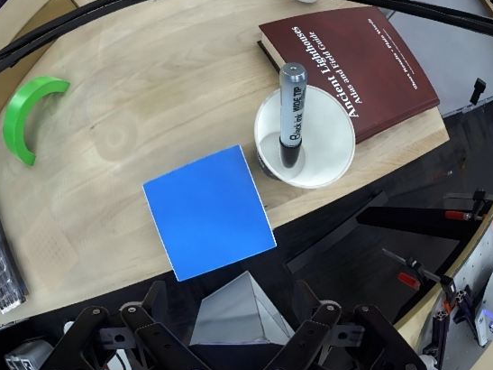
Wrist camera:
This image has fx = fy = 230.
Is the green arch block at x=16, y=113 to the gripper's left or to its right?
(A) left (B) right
A
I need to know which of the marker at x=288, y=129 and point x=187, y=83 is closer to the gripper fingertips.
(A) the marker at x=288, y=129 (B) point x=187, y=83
A
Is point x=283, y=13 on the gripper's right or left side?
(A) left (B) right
B
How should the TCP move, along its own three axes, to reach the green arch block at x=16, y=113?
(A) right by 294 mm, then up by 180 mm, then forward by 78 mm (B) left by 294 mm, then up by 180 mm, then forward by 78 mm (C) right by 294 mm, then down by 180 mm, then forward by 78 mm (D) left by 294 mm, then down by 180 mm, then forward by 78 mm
B
